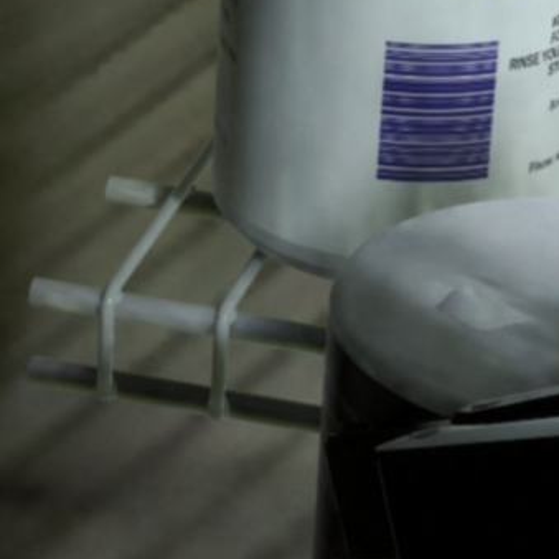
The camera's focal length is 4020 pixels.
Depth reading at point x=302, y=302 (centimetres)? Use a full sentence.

The estimated depth of point x=302, y=302 from the camera is 121 centimetres.

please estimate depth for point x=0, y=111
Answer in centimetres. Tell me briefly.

From the lens, point x=0, y=111 is about 121 centimetres away.

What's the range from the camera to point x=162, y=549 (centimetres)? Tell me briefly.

The z-distance from the camera to point x=162, y=549 is 126 centimetres.

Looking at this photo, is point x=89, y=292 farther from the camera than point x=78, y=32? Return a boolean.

False

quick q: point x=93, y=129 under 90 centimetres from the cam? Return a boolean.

False

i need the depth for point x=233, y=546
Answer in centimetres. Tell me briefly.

The camera is separated from point x=233, y=546 by 125 centimetres.

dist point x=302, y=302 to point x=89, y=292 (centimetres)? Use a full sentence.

The direct distance between point x=302, y=302 and point x=89, y=292 works out to 37 centimetres.

